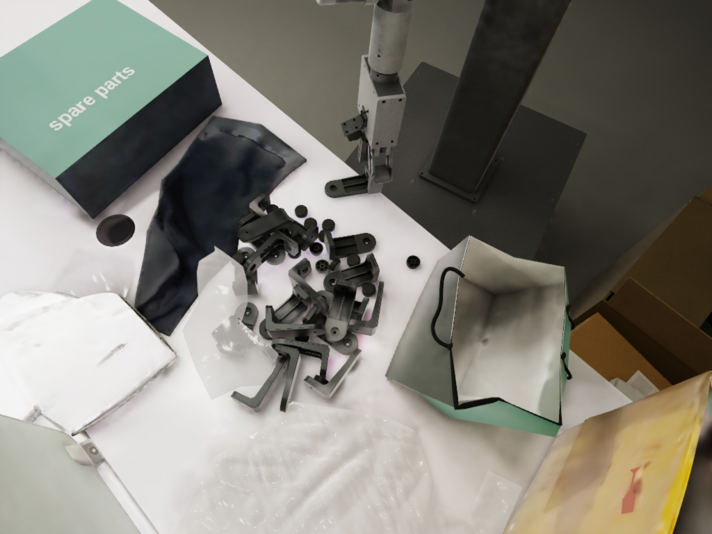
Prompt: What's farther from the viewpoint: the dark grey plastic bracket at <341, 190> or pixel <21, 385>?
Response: the dark grey plastic bracket at <341, 190>

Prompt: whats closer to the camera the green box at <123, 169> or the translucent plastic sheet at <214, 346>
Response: the translucent plastic sheet

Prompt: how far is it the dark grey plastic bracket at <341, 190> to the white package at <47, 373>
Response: 52 cm

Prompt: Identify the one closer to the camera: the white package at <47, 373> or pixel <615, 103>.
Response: the white package at <47, 373>

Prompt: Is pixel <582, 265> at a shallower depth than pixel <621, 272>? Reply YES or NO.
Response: NO

